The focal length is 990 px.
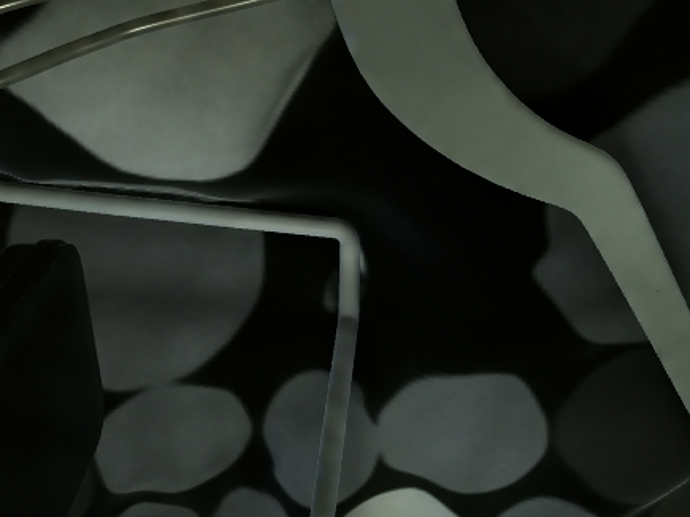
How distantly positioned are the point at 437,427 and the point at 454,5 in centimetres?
14.2

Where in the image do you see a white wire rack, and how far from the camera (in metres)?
[140, 206], 0.286 metres

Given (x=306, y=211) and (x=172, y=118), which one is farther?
(x=306, y=211)

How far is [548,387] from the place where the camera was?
277mm

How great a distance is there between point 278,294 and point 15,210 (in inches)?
3.17

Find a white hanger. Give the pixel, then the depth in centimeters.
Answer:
[471,116], 19.4 centimeters

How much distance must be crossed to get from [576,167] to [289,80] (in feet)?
0.238

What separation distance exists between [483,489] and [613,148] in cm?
12.2

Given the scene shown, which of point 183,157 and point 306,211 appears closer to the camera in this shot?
point 183,157

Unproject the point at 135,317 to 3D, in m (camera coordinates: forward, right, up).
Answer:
(0.296, -0.062, -0.018)

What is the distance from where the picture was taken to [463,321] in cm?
26.7

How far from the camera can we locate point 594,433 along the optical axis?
283mm

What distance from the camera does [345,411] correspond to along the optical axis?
10.12 inches

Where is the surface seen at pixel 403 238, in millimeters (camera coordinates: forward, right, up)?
(273, 16, 5)

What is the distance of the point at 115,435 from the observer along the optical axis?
1.038ft

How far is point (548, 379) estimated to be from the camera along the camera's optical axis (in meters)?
0.275

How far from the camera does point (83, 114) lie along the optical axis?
0.817 ft

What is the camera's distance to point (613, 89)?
0.747 ft

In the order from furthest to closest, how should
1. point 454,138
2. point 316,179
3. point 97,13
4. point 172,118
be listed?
point 316,179 > point 172,118 > point 97,13 > point 454,138
